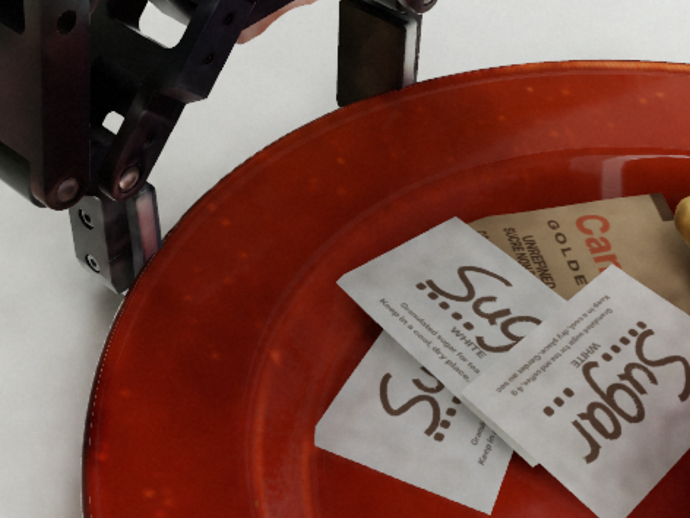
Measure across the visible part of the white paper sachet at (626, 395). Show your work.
Real size ~ 4.1 cm
Edge pixels: (544, 321), (687, 450)
Apparent size = sqrt((687 - 544)**2 + (450 - 321)**2) = 193 px
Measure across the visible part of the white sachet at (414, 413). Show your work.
Real size ~ 4.0 cm
Edge pixels: (343, 385), (512, 453)
Apparent size = sqrt((512 - 343)**2 + (453 - 385)**2) = 182 px
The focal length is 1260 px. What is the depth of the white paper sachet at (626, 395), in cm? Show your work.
Depth = focal length * real size / apparent size = 1260 * 4.1 / 193 = 26.8 cm
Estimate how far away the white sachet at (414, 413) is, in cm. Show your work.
Depth = focal length * real size / apparent size = 1260 * 4.0 / 182 = 27.7 cm
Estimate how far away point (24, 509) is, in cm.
26.9
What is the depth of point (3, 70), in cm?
24.8
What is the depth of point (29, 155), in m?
0.254
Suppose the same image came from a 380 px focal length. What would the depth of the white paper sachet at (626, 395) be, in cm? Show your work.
Depth = focal length * real size / apparent size = 380 * 4.1 / 193 = 8.1 cm
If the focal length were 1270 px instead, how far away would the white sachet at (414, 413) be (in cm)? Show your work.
Depth = focal length * real size / apparent size = 1270 * 4.0 / 182 = 27.9 cm
